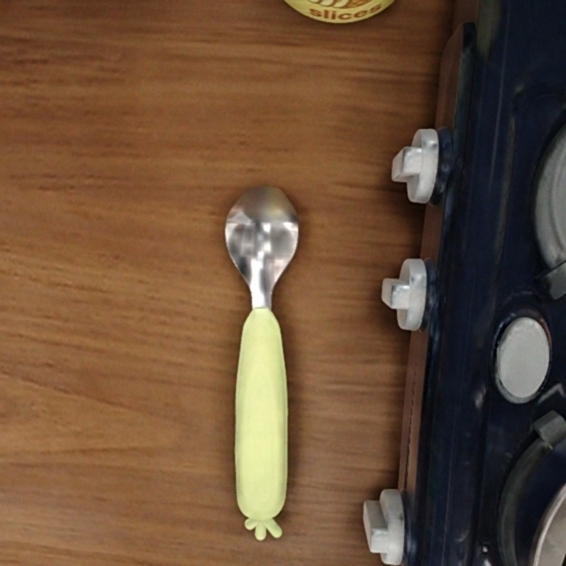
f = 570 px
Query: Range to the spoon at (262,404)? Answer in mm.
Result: 227 mm or so.
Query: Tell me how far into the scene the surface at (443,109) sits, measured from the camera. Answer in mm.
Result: It's 215 mm away.
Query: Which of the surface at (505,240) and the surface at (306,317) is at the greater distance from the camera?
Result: The surface at (306,317), it's more distant.
